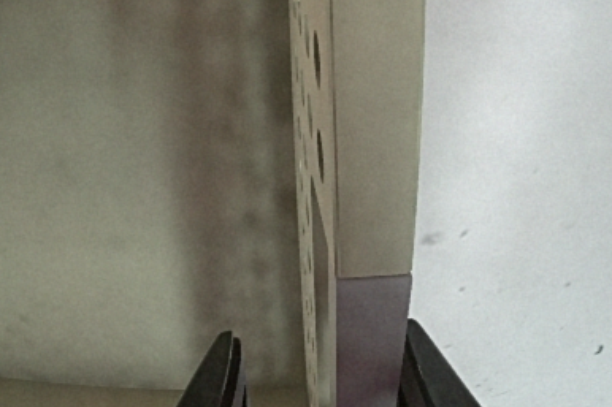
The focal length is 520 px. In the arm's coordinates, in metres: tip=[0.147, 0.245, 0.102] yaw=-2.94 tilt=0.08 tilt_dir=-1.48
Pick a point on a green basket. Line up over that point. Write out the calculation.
Green basket: at (211, 171)
Going straight down, the gripper lands at: (308, 259)
Gap right in the picture: about -0.028 m
Gap up in the picture: about 0.007 m
Picture right, in the arm's axes = (cos(yaw), sin(yaw)) = (cos(-2.94), sin(-2.94)) = (-0.980, -0.200)
Picture up, in the arm's axes = (-sin(yaw), cos(yaw)) = (0.200, -0.980)
Move = gap right * picture right + gap up * picture up = -0.028 * (-0.980, -0.200) + 0.007 * (0.200, -0.980) = (0.029, -0.001) m
New position = tip + move = (0.147, 0.245) + (0.029, -0.001) = (0.176, 0.244) m
Distance to move = sqrt(0.029^2 + (-0.001)^2) = 0.029 m
Lined up before moving (within 0.02 m)? 0.029 >= 0.02, so no
